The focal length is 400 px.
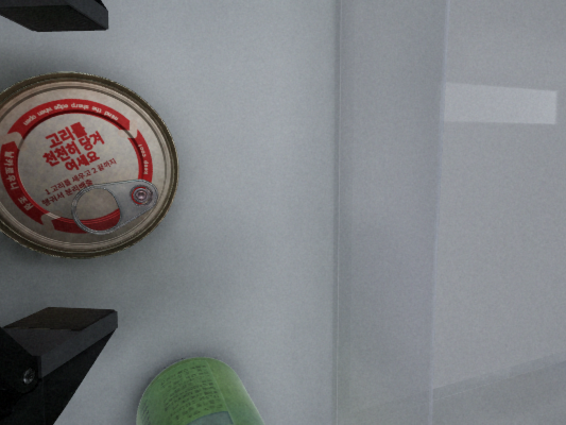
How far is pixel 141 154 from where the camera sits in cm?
17.6

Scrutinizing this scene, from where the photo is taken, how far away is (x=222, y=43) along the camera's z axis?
0.213 meters

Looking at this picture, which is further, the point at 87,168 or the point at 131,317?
the point at 131,317

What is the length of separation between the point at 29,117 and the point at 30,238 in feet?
0.155

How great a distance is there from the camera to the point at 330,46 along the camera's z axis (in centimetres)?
23.6

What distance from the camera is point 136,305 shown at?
209 millimetres

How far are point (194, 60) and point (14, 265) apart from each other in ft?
0.426

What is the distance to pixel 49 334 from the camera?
12.3cm

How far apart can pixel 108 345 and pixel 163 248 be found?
55mm

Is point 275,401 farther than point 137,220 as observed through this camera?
Yes

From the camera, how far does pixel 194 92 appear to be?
0.689ft

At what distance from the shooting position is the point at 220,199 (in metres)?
0.220

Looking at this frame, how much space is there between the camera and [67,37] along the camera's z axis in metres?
0.187

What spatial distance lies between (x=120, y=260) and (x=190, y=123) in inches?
3.09

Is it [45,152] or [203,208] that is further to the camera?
[203,208]

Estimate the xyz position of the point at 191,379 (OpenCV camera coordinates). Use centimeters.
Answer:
(-4.4, 8.0, 19.3)

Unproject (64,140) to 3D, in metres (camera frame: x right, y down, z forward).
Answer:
(-0.088, -0.029, 0.165)

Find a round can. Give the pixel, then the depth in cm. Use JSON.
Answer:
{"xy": [99, 166], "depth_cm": 17.0}
